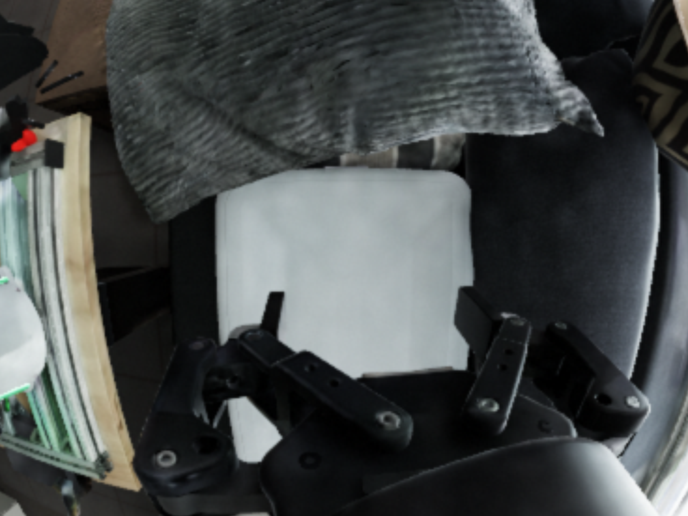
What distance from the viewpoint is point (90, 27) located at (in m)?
0.609

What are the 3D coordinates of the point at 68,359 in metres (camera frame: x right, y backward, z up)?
(-0.370, -0.347, -0.141)

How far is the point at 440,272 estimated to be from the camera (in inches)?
21.19

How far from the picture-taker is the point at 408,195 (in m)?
0.518

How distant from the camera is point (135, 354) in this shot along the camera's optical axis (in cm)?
111.8

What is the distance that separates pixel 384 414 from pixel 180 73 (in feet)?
1.264

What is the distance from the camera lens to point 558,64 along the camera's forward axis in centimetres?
25.7

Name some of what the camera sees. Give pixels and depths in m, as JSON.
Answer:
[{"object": "dark grey pillow", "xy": [408, 28], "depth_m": 0.237}]

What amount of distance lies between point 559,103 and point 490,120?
0.237 feet

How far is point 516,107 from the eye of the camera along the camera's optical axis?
0.273 m

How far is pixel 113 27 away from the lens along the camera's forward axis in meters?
0.304

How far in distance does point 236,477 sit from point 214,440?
10mm

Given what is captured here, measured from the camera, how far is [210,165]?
1.220ft

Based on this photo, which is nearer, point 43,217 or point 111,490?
point 43,217

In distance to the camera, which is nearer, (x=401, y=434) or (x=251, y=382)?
(x=401, y=434)

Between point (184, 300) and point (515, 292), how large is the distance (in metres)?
0.618

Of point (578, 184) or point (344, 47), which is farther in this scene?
point (578, 184)

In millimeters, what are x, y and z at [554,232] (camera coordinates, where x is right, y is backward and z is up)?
(281, -402, 33)
